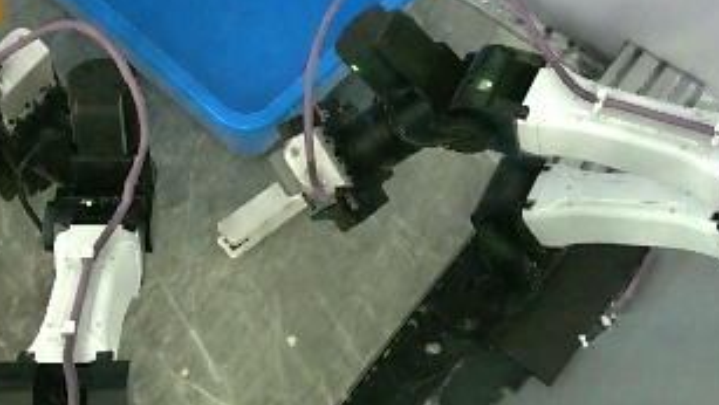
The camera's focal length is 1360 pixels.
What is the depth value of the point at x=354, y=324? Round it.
133 centimeters
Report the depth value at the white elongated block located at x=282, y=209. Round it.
134 centimeters
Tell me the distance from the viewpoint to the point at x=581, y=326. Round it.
133 centimeters
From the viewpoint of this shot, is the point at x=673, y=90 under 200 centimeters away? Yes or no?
Yes
